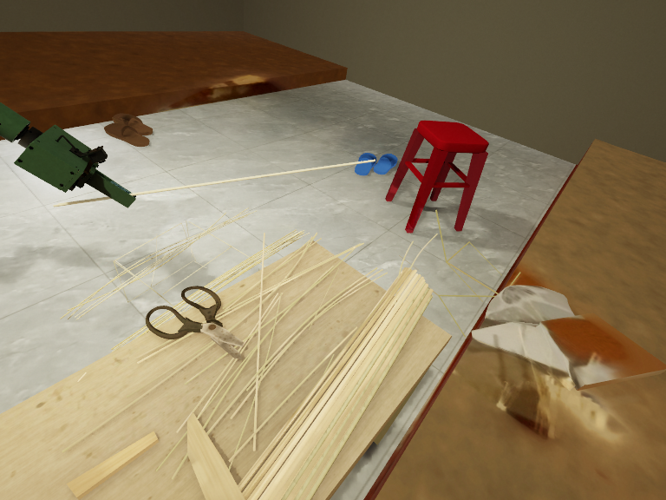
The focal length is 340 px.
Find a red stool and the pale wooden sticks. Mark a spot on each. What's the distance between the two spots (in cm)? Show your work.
Red stool: pixel (459, 136), depth ~ 142.5 cm
Pale wooden sticks: pixel (291, 476), depth ~ 38.5 cm
Difference in the image plane ~ 94.3 cm
Depth difference = 142.5 - 38.5 = 104.0 cm
Total distance = sqrt(difference in the image plane**2 + depth difference**2) = sqrt(94.3**2 + 104.0**2) = 140.4 cm
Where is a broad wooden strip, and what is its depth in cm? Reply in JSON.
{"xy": [217, 475], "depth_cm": 37.8}
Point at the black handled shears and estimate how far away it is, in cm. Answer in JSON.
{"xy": [217, 332], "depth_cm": 52.1}
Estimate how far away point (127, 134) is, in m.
1.908
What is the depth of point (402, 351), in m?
0.568
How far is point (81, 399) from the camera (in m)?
0.438
